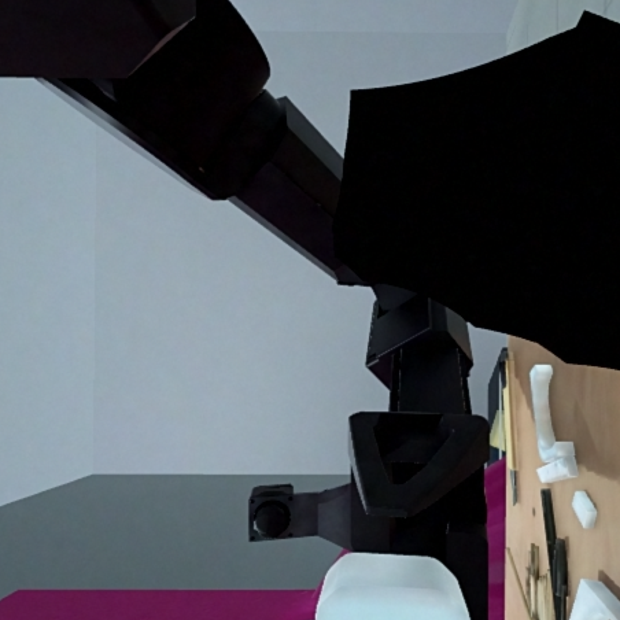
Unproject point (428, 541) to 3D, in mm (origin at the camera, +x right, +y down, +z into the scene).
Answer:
(65, 124, 197)

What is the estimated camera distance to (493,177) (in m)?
0.018

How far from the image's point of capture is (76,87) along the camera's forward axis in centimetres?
28.6

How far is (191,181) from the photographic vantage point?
0.337m

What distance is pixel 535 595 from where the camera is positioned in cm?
33.1

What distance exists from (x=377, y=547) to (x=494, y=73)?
0.216 meters

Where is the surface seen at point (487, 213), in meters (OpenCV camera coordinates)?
(0.008, -0.004, 0.018)

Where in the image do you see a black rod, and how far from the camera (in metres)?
[547,509], 0.313 metres

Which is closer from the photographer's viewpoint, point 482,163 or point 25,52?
point 482,163

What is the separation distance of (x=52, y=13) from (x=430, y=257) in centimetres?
26.5

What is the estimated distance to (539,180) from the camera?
1.7cm

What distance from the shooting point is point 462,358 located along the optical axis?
407 mm

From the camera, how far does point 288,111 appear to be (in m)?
0.366

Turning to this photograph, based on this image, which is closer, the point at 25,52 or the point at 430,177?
the point at 430,177

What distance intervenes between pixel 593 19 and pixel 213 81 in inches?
12.99

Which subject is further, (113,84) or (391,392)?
(391,392)

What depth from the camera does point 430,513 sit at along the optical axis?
0.652ft
